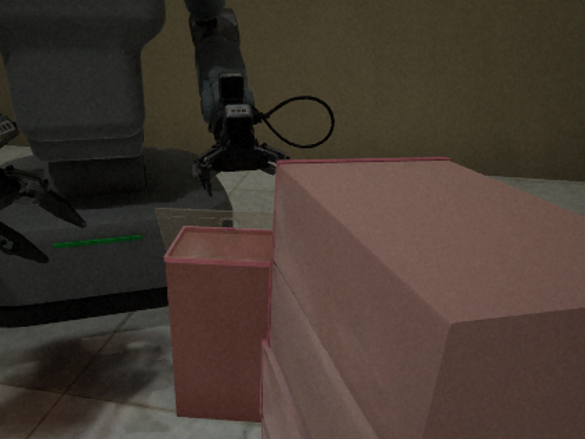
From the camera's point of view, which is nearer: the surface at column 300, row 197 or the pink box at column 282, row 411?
The surface at column 300, row 197
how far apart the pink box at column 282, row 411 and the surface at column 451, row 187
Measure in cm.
28.7 cm
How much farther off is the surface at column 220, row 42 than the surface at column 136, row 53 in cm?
23.3 cm
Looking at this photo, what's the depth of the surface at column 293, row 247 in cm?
44.2 cm
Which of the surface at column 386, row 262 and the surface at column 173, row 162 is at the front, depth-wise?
The surface at column 386, row 262
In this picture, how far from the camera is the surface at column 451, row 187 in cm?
43.3 cm
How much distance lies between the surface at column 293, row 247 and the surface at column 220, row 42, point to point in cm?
69.9 cm
